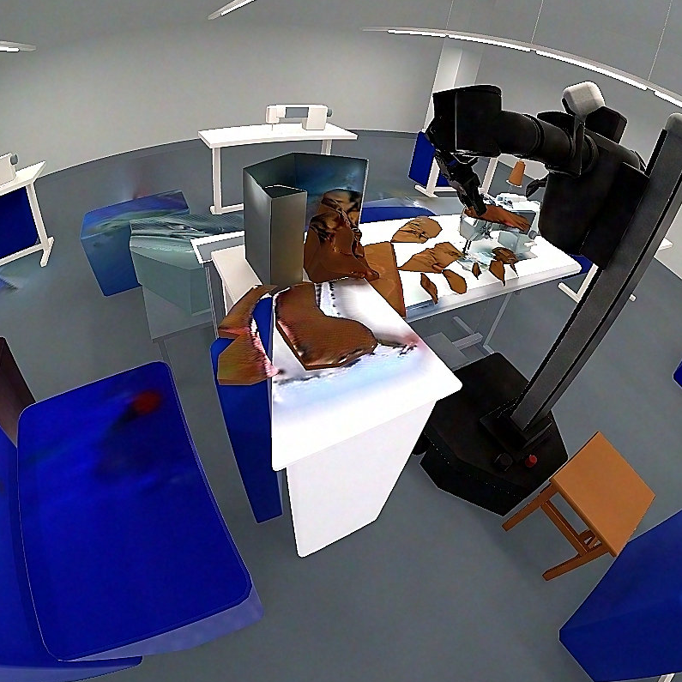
Q1. Where along the depth axis is the spot at pixel (21, 456), counting from the camera, in mm? Format: JSON
A1. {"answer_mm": 557}

Q2. Where along the depth axis is the wooden stool near (618, 507), counting from the camera, in mm? Format: JSON
A2. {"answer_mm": 881}

Q3. Where along the depth axis is the white panel near (298, 401), counting from the camera, in mm? Format: JSON
A3. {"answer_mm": 679}

Q4. Where along the depth axis is the spot at pixel (238, 230), counting from the camera, in mm? Format: JSON
A4. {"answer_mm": 1947}

Q5. Where along the depth axis is the spot at pixel (381, 489), counting from the camera, in mm? Format: JSON
A5. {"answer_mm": 1005}

